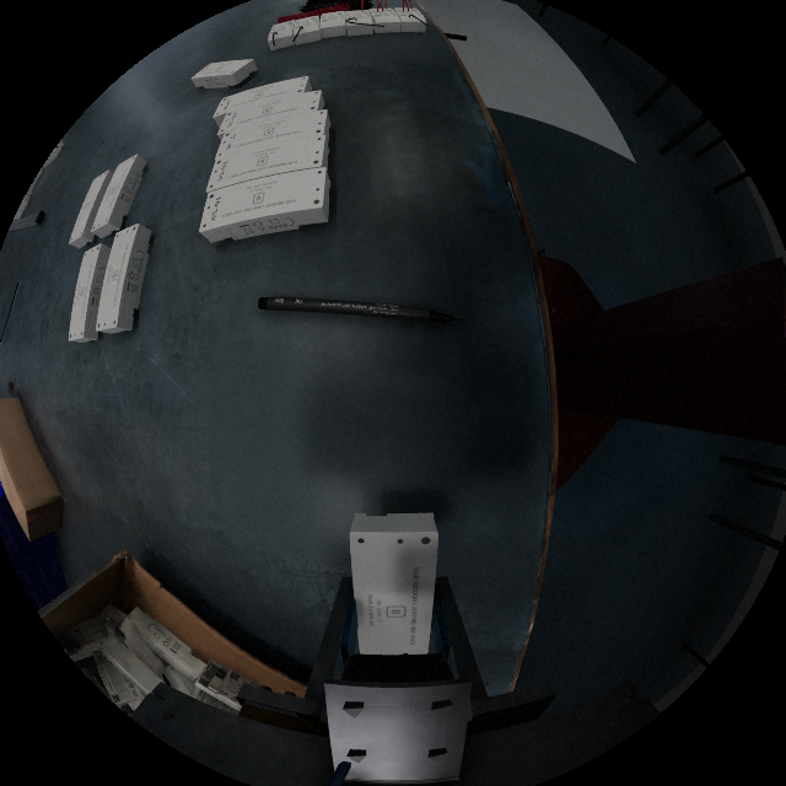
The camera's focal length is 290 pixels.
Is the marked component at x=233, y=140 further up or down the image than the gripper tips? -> The marked component at x=233, y=140 is further up in the image.
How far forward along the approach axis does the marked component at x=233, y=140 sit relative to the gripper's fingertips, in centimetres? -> That'd be 2.6 centimetres.
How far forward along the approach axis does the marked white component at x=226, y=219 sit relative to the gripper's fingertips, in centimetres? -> That'd be 2.8 centimetres.
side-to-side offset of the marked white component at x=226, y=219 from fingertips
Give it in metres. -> About 0.116 metres left, I think.
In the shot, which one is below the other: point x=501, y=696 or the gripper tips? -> Point x=501, y=696 appears below the gripper tips in the shot.
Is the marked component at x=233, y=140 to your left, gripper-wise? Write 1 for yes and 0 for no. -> 1
